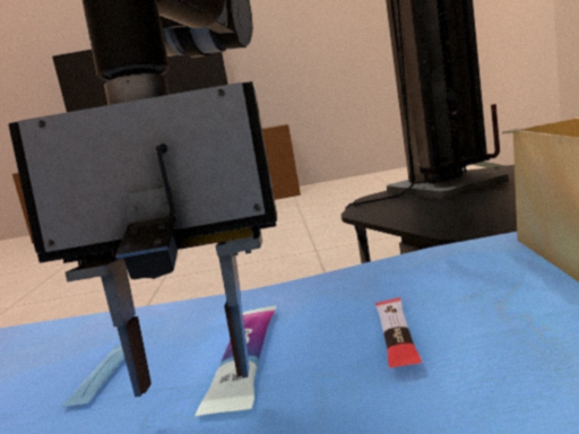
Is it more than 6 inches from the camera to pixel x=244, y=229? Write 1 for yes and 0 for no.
1
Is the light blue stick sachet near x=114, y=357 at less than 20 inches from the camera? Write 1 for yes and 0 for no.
1
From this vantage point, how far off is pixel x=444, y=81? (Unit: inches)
approximately 38.6 inches
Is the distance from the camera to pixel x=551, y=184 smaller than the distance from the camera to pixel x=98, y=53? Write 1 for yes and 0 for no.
0
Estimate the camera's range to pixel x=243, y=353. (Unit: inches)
approximately 12.1 inches
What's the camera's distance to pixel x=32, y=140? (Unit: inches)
approximately 11.2 inches
